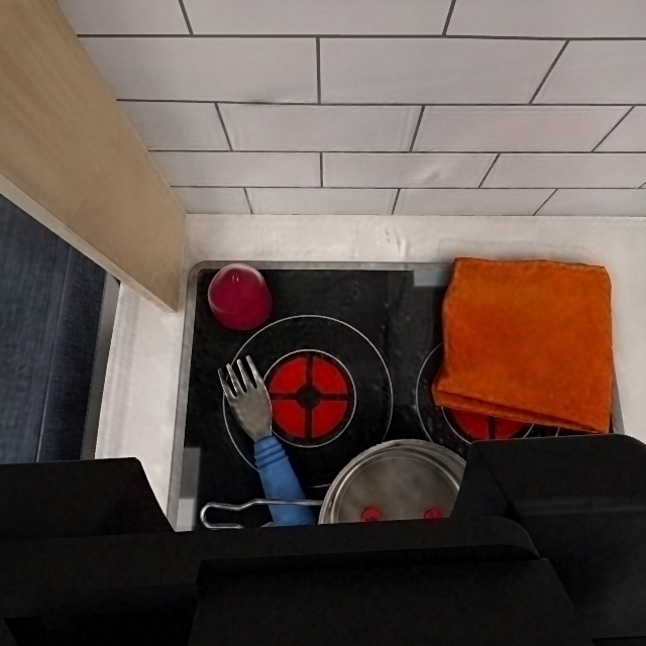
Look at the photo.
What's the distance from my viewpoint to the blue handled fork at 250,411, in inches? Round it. 11 in
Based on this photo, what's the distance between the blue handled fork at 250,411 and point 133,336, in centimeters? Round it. 9 cm
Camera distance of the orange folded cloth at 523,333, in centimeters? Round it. 29 cm
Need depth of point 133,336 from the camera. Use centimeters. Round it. 30 cm
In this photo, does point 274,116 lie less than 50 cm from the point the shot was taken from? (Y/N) Y
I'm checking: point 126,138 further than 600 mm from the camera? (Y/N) N
